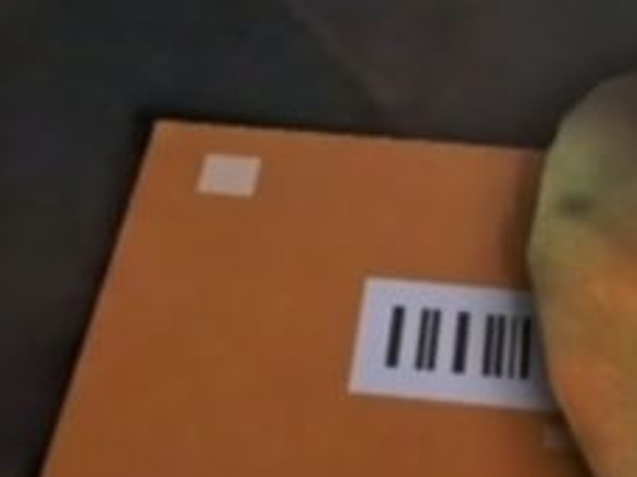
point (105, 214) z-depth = 33 centimeters.
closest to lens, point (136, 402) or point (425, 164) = Point (136, 402).
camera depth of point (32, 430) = 29 centimeters.
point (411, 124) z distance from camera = 35 centimeters.
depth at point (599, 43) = 37 centimeters.
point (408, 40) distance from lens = 38 centimeters.
